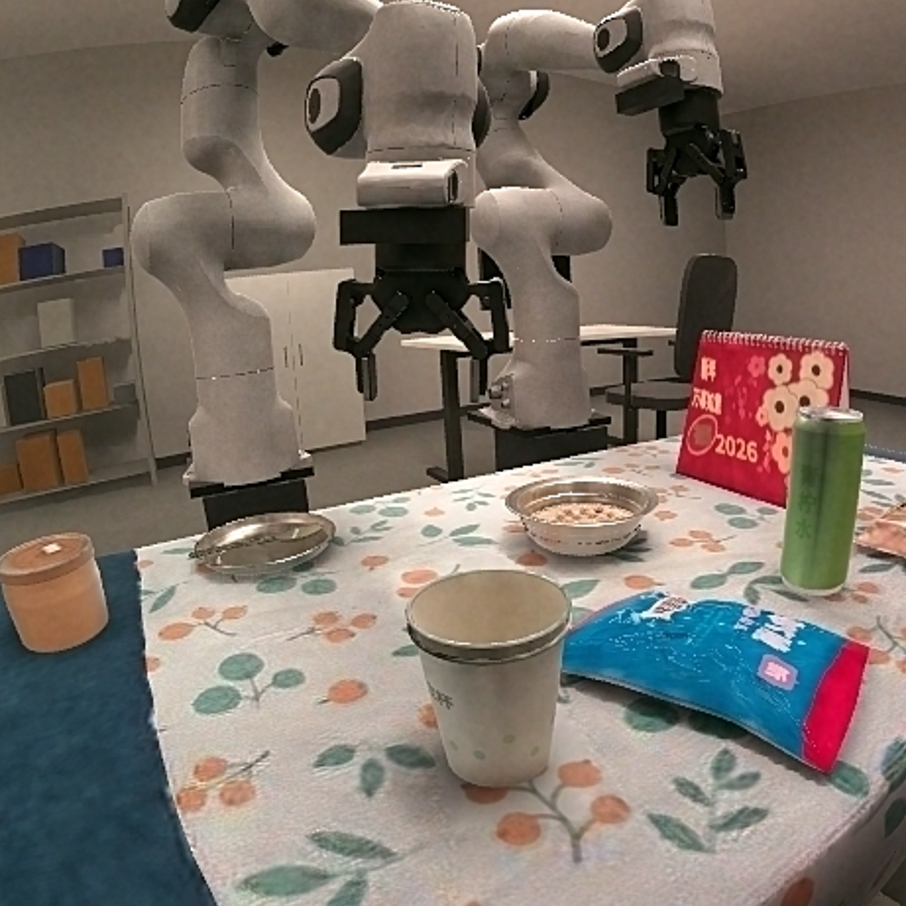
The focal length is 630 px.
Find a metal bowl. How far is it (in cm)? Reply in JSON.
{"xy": [531, 498], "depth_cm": 58.6}
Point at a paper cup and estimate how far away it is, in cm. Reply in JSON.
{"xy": [468, 622], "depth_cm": 30.3}
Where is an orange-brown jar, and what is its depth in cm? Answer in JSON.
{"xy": [57, 600], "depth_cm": 35.9}
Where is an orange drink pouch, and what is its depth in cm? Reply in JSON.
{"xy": [905, 527], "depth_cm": 47.2}
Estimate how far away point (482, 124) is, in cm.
52.4
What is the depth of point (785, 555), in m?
0.44
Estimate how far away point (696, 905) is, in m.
0.19
